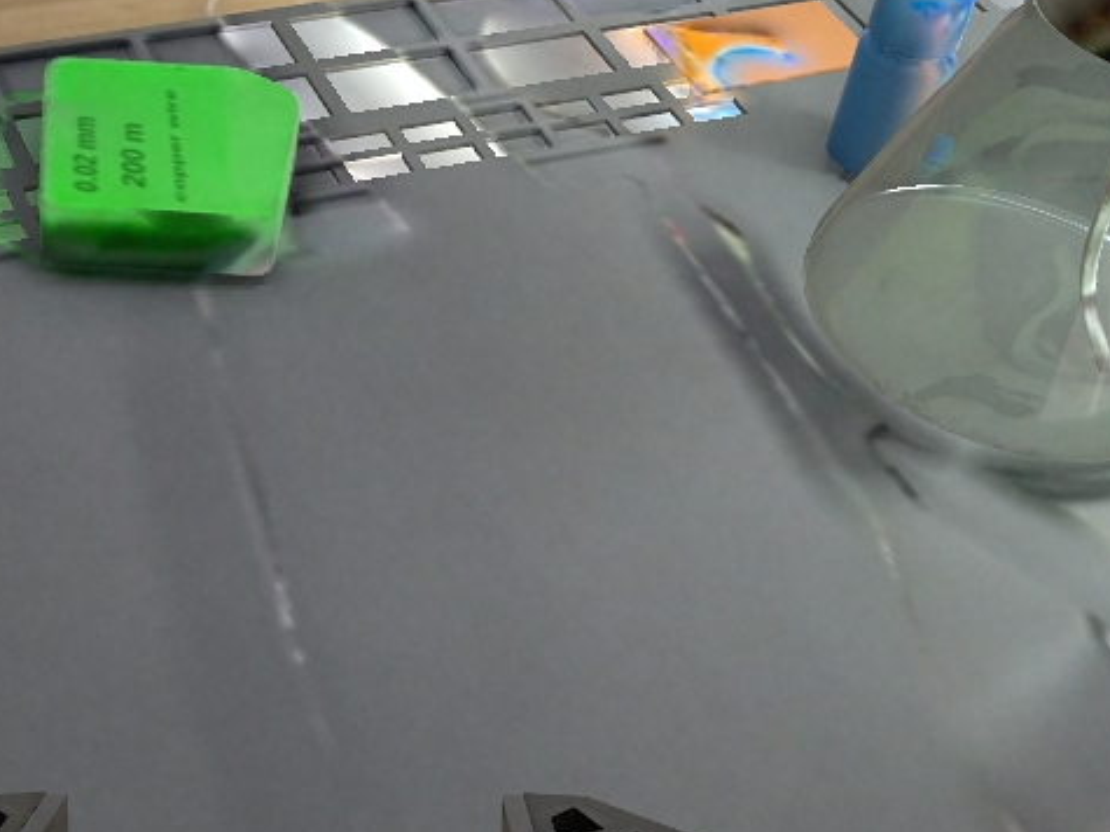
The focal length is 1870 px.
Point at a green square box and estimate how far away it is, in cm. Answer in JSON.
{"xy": [223, 188], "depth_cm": 34.4}
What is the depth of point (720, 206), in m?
0.380
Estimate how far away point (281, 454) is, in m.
0.318
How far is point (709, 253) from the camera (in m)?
0.369
